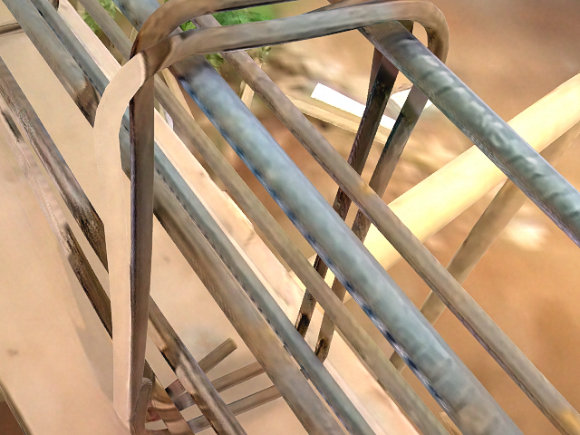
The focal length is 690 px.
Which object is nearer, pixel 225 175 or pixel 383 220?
pixel 383 220

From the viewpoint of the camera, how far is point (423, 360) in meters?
0.167

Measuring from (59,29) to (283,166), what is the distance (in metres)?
0.372

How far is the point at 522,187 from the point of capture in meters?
0.221

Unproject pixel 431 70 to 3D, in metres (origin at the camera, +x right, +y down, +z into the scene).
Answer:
(0.049, -0.050, 0.235)

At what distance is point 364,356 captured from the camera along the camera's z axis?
1.092ft

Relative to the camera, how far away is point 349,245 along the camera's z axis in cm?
17.9

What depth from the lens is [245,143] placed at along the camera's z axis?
19.4 cm

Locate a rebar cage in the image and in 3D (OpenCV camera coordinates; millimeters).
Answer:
[440,360], at (36, 35, 166)

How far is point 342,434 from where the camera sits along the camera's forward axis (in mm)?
221

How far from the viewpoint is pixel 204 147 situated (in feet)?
1.258

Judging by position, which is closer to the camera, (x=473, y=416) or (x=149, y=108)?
(x=473, y=416)

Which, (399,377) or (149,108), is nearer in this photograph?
(149,108)

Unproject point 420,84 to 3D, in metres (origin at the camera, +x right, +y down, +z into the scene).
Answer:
(0.045, -0.046, 0.238)

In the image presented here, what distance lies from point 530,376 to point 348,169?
0.107 meters

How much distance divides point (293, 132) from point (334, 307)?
0.094 m

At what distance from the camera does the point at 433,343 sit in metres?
0.168

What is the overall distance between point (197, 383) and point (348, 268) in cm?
17.0
